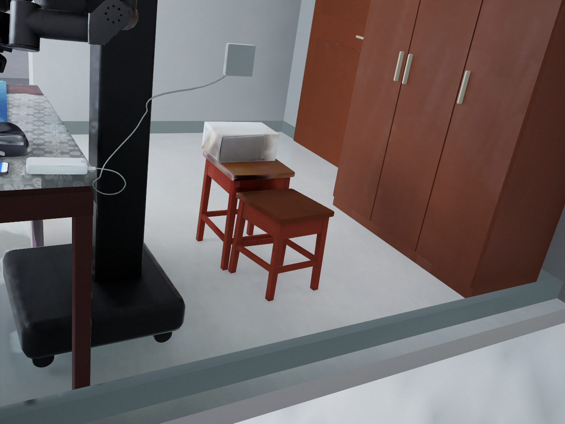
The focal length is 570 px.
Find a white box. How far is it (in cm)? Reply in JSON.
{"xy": [241, 143], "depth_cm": 276.1}
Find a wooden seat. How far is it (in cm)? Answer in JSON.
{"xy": [254, 173], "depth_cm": 267.8}
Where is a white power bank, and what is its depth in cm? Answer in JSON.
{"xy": [81, 169], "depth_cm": 151.4}
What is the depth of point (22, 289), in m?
2.021
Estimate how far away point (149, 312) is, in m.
2.043
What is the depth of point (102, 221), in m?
2.033
